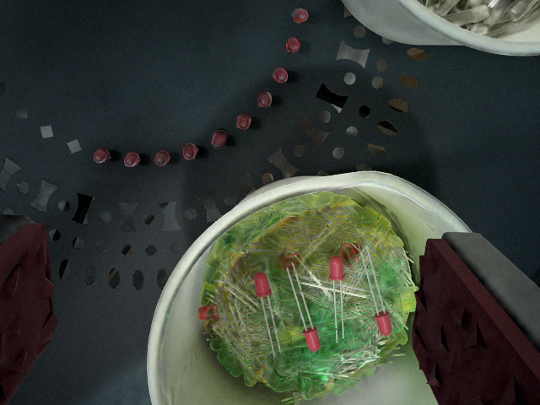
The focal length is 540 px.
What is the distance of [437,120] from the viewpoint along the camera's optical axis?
0.235 meters

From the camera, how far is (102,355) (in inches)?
9.65

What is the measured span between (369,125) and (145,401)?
0.160m

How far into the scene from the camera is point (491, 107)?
9.24 inches

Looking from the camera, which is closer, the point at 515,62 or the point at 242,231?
the point at 242,231

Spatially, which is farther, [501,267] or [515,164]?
[515,164]

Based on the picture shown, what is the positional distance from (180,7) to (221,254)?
10.2 centimetres

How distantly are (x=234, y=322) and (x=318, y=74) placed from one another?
0.108 metres

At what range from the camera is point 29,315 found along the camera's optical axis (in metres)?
0.066

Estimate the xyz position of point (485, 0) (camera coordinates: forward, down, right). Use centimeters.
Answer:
(19.0, -7.0, 7.5)

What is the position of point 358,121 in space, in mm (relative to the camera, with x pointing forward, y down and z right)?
(233, -34, 38)

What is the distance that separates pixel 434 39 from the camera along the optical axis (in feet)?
0.577

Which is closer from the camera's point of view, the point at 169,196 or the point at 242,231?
the point at 242,231

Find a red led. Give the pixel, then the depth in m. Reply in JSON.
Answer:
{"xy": [263, 284], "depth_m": 0.200}

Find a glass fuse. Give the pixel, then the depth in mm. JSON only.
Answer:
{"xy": [522, 4], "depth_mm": 186}

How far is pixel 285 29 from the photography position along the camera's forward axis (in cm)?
22.5

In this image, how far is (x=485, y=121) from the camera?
0.773 ft

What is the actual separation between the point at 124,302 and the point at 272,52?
12.6 cm

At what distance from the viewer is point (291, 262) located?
0.206 meters
